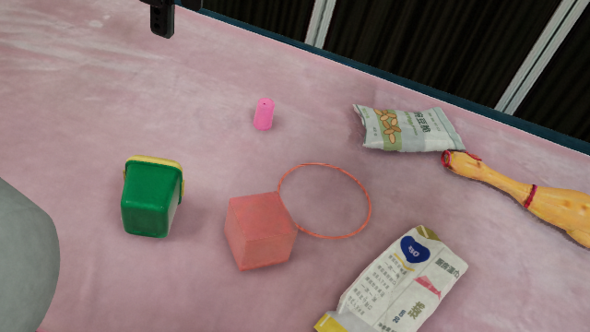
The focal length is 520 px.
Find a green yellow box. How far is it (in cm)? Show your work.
Position in the image: (143, 211)
Edge pixels: (149, 236), (155, 156)
Apparent span = √((155 - 149)² + (236 - 156)²) = 80 px
Real span ≈ 10.4 cm
Distance = focal length × real span / apparent span = 520 × 10.4 / 80 = 67.6 cm
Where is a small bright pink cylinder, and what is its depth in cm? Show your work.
Position in the image: (263, 113)
Edge pixels: (260, 129), (268, 97)
Apparent span = √((268 - 260)² + (129 - 97)²) = 33 px
Real span ≈ 5.3 cm
Distance = focal length × real span / apparent span = 520 × 5.3 / 33 = 83.5 cm
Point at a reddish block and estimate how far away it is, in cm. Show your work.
Position in the image: (267, 241)
Edge pixels: (253, 194), (268, 265)
Apparent span = √((268 - 253)² + (265 - 194)²) = 73 px
Real span ≈ 9.5 cm
Distance = focal length × real span / apparent span = 520 × 9.5 / 73 = 67.7 cm
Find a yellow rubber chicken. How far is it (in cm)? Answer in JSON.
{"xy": [573, 208], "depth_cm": 79.2}
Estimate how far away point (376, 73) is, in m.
1.037
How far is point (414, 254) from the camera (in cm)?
72.1
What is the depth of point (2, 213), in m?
0.222
